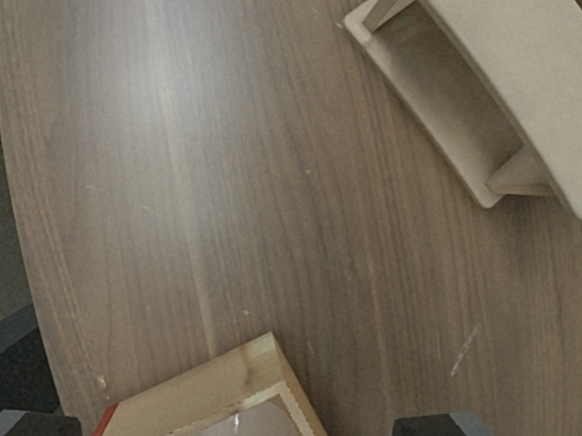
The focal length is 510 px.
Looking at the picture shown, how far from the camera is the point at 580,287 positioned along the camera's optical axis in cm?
32.8

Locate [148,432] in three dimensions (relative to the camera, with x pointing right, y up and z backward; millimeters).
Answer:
(-71, -108, -234)

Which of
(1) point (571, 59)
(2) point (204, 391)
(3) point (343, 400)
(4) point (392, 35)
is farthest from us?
(3) point (343, 400)

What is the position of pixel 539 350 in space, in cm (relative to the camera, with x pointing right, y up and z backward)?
(17.9, -9.2, -32.8)

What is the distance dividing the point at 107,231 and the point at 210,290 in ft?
0.240

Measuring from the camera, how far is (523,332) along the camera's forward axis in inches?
12.84

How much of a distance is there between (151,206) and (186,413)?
12.6cm

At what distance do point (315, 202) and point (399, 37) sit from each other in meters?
0.115

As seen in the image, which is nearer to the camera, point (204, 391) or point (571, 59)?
point (571, 59)

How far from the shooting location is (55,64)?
288mm

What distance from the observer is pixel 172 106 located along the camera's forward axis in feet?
0.973

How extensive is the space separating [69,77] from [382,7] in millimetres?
191

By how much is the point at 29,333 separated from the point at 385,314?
625 mm

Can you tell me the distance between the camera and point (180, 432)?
0.222 m

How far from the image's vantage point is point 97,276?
0.982 feet

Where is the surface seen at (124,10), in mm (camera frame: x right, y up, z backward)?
(-102, 131, -290)

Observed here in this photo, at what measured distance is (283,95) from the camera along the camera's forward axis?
302 mm

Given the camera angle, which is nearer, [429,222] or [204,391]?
[204,391]

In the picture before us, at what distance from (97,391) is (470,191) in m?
0.272

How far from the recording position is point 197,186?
11.86 inches

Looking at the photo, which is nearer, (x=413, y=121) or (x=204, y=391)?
(x=204, y=391)

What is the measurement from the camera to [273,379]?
0.232 meters

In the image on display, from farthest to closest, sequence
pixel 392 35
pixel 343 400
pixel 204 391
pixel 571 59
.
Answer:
pixel 343 400 → pixel 392 35 → pixel 204 391 → pixel 571 59
